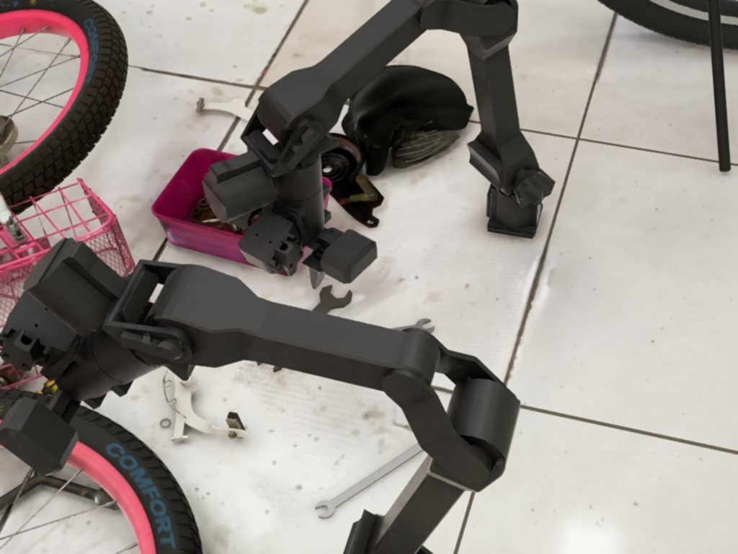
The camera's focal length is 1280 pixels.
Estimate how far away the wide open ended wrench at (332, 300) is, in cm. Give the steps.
Actual size ≈ 3.8 cm
Edge pixels: (319, 296), (346, 305)
Apparent size = √((346 - 319)² + (305 - 296)²) = 28 px
Depth = focal length × actual size / apparent size = 1280 × 3.8 / 28 = 173.7 cm
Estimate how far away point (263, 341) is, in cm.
100.1
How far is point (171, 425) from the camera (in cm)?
150.1
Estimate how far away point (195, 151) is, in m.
1.742
